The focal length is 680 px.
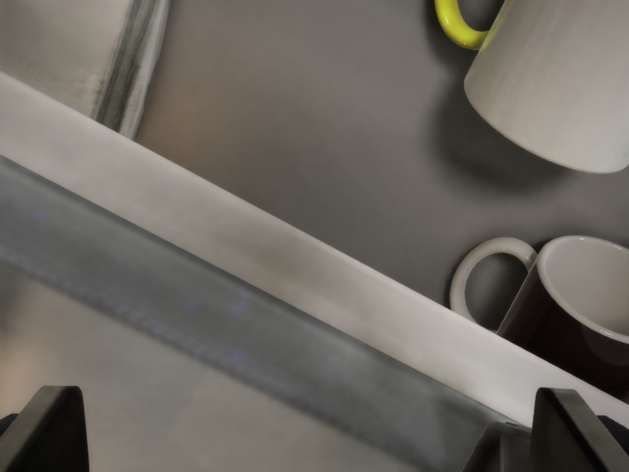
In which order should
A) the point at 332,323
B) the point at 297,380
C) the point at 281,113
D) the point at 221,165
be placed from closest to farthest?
1. the point at 297,380
2. the point at 332,323
3. the point at 281,113
4. the point at 221,165

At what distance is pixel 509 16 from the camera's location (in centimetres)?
27.2

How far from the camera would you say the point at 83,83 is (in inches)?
13.31

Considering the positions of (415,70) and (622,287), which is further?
(622,287)

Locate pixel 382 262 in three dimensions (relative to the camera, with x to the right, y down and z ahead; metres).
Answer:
(0.044, 0.017, 0.431)

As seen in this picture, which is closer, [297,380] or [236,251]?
[297,380]

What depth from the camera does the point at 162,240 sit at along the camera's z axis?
23.8 cm

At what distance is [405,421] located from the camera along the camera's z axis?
0.757 ft

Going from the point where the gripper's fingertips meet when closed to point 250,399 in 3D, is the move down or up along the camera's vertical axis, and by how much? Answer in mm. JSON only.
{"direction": "down", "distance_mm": 20}

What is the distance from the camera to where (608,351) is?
33.0cm

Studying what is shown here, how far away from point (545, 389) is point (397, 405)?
11.7 cm

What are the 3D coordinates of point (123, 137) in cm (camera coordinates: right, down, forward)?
(-8.5, -4.4, 30.0)

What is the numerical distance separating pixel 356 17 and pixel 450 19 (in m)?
0.052

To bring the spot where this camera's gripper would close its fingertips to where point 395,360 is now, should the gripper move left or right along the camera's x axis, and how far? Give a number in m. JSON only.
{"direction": "right", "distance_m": 0.030}

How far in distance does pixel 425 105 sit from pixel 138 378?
0.703 ft

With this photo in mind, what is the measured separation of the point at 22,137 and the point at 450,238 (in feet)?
0.806

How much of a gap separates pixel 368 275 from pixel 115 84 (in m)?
0.166

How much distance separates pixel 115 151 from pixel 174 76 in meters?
0.107

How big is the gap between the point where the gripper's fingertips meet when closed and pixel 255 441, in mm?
102

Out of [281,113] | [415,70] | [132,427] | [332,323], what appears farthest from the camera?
[281,113]

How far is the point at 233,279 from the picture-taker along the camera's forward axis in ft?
0.787

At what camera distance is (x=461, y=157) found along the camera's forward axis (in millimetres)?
375

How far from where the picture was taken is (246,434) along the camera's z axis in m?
0.232

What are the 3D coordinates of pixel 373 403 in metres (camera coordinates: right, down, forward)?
(0.020, 0.057, 0.230)

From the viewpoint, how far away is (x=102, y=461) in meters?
0.263

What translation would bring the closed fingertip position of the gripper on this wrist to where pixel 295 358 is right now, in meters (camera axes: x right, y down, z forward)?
(-0.006, 0.008, 0.087)

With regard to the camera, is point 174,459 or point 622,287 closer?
point 174,459
